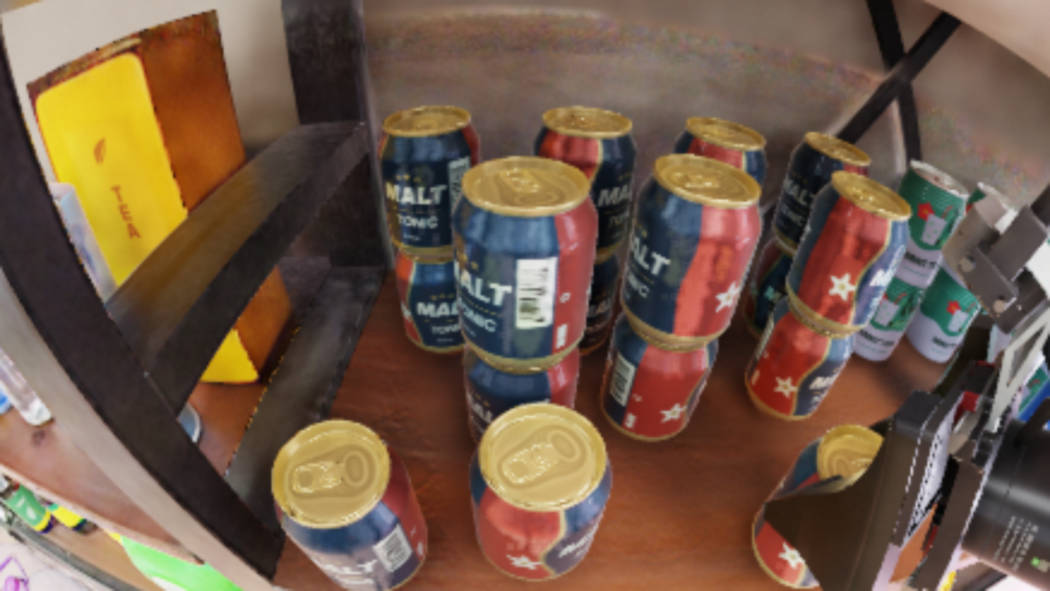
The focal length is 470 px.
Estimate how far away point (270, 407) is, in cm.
31.5
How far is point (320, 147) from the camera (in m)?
0.305
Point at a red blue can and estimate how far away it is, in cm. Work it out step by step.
Location: (541, 484)
Opposite edges: (471, 492), (610, 492)
Size in pixels = 610 - 471 = 139 px
True size ≈ 5.9 cm
Depth = focal length · true size / size in pixels = 470 · 5.9 / 139 = 19.9 cm
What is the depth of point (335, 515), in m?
0.171
